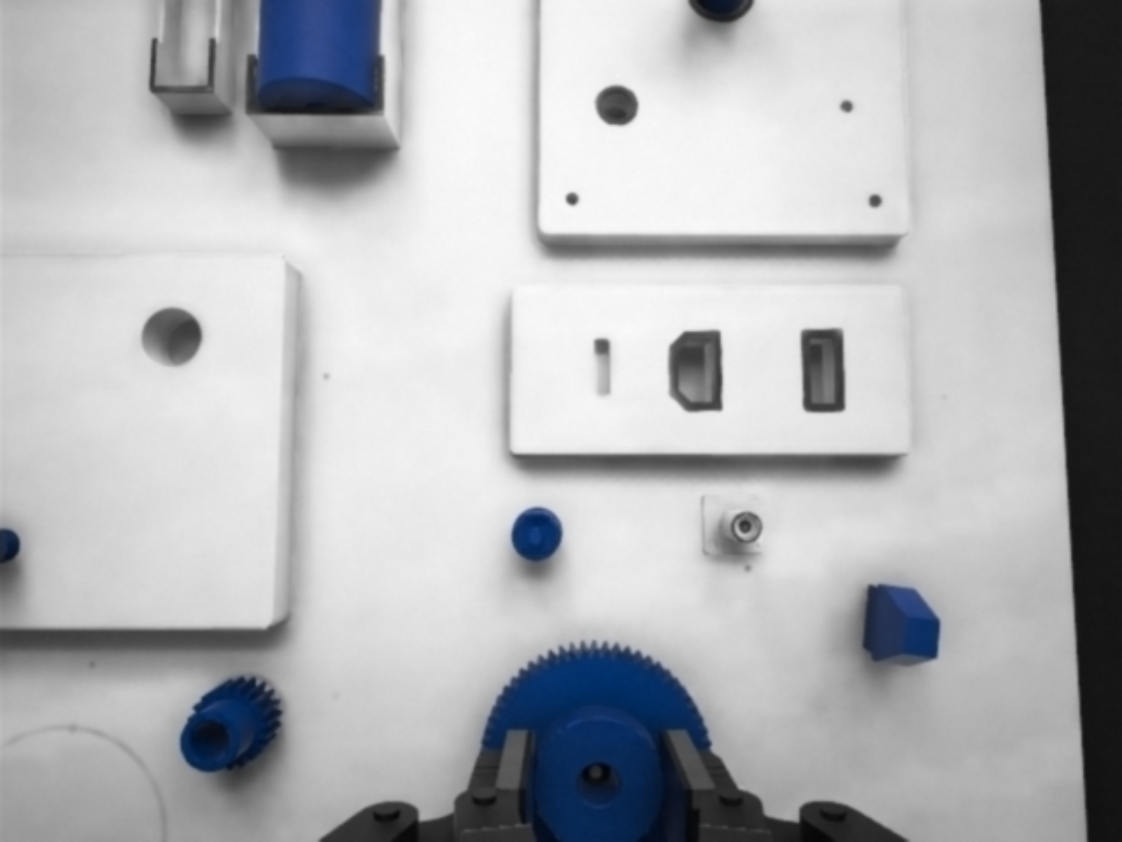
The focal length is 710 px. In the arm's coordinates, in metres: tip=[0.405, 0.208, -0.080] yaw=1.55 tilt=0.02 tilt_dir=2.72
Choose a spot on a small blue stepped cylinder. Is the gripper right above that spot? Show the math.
Small blue stepped cylinder: pixel (540, 544)
Going straight down, the gripper lands at: (595, 765)
Error right in the image ≈ -0.014 m
Error up in the image ≈ 0.057 m
Image right, in the arm's axes = (cos(yaw), sin(yaw)) = (cos(1.55), sin(1.55)) = (0.021, 1.000)
Image up, in the arm's axes = (-sin(yaw), cos(yaw)) = (-1.000, 0.021)
Move = error right · image right + error up · image up = -0.014 · (0.021, 1.000) + 0.057 · (-1.000, 0.021) = (-0.057, -0.013) m
New position = tip + move = (0.405, 0.208) + (-0.057, -0.013) = (0.348, 0.195) m
Length of the move = √((-0.057)² + (-0.013)²) = 0.058 m
Lined up (within 0.02 m)? 0.058 ≥ 0.02, so no
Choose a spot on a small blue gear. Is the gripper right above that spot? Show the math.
Small blue gear: pixel (244, 713)
Going straight down, the gripper lands at: (595, 765)
Error right in the image ≈ -0.095 m
Error up in the image ≈ 0.012 m
Image right, in the arm's axes = (cos(yaw), sin(yaw)) = (cos(1.55), sin(1.55)) = (0.021, 1.000)
Image up, in the arm's axes = (-sin(yaw), cos(yaw)) = (-1.000, 0.021)
Move = error right · image right + error up · image up = -0.095 · (0.021, 1.000) + 0.012 · (-1.000, 0.021) = (-0.014, -0.095) m
New position = tip + move = (0.405, 0.208) + (-0.014, -0.095) = (0.391, 0.113) m
Length of the move = √((-0.014)² + (-0.095)²) = 0.096 m
Lined up (within 0.02 m)? 0.096 ≥ 0.02, so no
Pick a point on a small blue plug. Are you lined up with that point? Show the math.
Small blue plug: pixel (887, 623)
Going straight down, the gripper lands at: (595, 765)
Error right in the image ≈ 0.080 m
Error up in the image ≈ 0.037 m
Image right, in the arm's axes = (cos(yaw), sin(yaw)) = (cos(1.55), sin(1.55)) = (0.021, 1.000)
Image up, in the arm's axes = (-sin(yaw), cos(yaw)) = (-1.000, 0.021)
Move = error right · image right + error up · image up = 0.080 · (0.021, 1.000) + 0.037 · (-1.000, 0.021) = (-0.035, 0.081) m
New position = tip + move = (0.405, 0.208) + (-0.035, 0.081) = (0.370, 0.289) m
Length of the move = √((-0.035)² + 0.081²) = 0.088 m
Lined up (within 0.02 m)? 0.088 ≥ 0.02, so no
